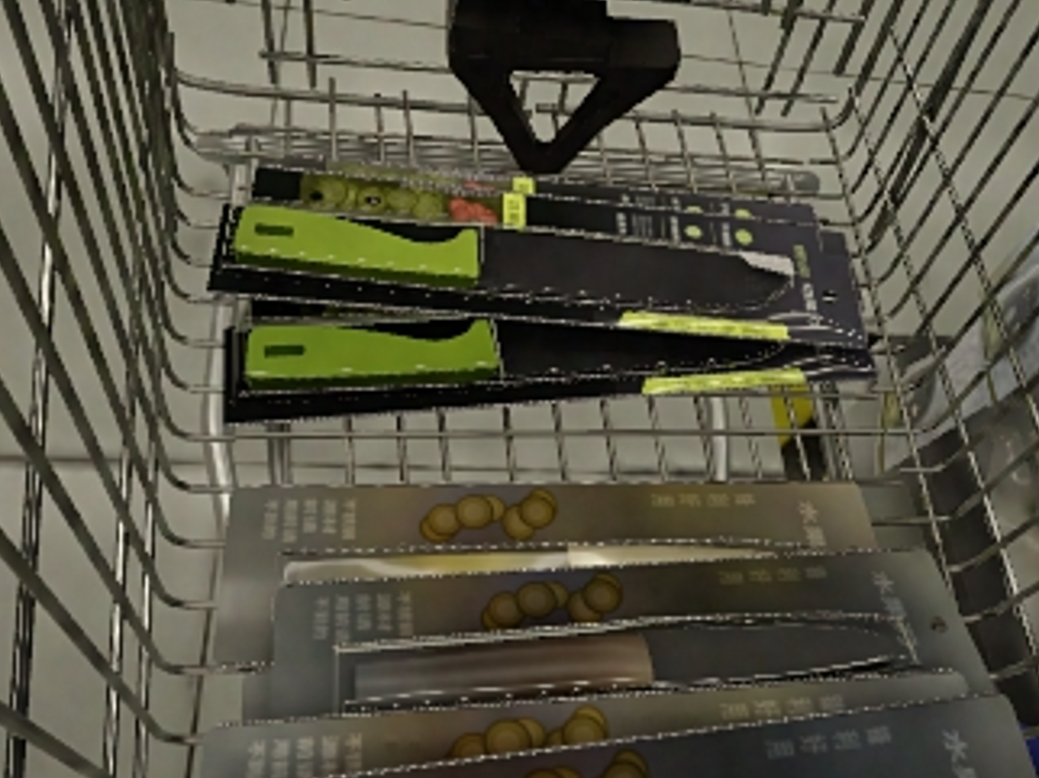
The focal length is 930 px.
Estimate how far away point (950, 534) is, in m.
0.812
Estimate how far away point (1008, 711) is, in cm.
36.0
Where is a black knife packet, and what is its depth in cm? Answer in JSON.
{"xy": [634, 246], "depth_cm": 48.6}
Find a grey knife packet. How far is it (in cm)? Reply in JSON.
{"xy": [527, 647], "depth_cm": 35.4}
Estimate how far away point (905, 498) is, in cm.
88.9
